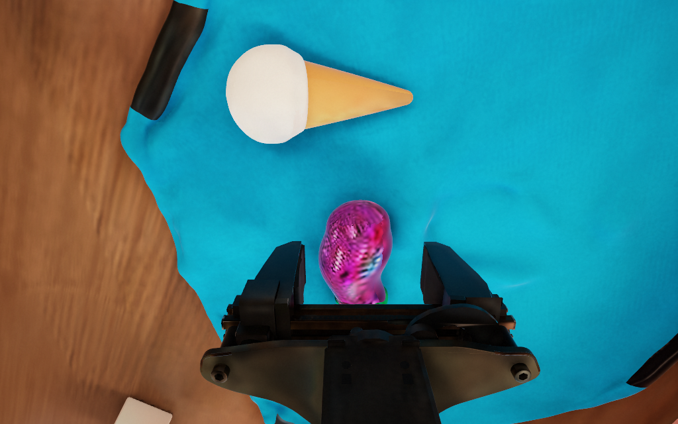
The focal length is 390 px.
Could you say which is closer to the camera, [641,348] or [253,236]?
[253,236]

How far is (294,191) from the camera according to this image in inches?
7.58

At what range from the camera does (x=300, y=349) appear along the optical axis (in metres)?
0.114

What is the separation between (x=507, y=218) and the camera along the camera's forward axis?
0.199 m

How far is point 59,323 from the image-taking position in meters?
0.225

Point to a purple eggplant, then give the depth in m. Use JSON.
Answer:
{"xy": [356, 227], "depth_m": 0.166}

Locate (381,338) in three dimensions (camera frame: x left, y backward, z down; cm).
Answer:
(-1.3, -11.4, 3.8)

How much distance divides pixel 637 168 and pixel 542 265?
0.215 feet

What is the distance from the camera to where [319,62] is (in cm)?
16.8

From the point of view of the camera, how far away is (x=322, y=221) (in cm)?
19.9

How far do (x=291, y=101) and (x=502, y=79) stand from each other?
9.9 cm

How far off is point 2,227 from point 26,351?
0.274ft

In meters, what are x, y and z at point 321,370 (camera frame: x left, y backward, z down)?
(0.005, -0.117, 0.048)

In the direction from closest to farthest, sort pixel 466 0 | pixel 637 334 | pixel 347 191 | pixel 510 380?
pixel 510 380
pixel 466 0
pixel 347 191
pixel 637 334

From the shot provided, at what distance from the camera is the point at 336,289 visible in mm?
183

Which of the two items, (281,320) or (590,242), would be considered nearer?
(281,320)

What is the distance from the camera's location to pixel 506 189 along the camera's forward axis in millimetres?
194

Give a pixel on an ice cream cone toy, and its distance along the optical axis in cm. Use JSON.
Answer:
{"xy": [280, 104], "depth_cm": 14.0}

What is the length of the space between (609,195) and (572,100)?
0.054 m
